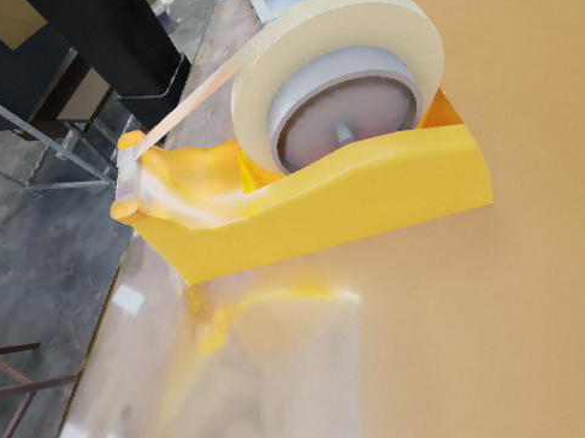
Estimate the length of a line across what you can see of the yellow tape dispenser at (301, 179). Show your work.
True size ≈ 17.7 cm
Edge pixels: (133, 228), (469, 131)
Size in pixels = √((469 − 133)² + (228 − 131)²) = 350 px
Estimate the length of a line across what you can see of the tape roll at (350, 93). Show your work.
True size ≈ 9.4 cm
Edge pixels: (231, 111), (439, 35)
Size in pixels = √((439 − 231)² + (111 − 35)²) = 221 px
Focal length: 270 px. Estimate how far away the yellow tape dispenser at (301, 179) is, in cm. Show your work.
Depth = focal length × true size / size in pixels = 270 × 17.7 / 350 = 13.7 cm
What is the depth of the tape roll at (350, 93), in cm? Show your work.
Depth = focal length × true size / size in pixels = 270 × 9.4 / 221 = 11.5 cm
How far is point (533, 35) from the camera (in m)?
0.226
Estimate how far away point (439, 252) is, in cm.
17.1
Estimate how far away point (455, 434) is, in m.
0.135
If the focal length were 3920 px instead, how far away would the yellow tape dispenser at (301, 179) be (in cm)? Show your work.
Depth = focal length × true size / size in pixels = 3920 × 17.7 / 350 = 198.2 cm
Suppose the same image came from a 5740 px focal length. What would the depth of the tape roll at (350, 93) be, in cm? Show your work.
Depth = focal length × true size / size in pixels = 5740 × 9.4 / 221 = 244.1 cm
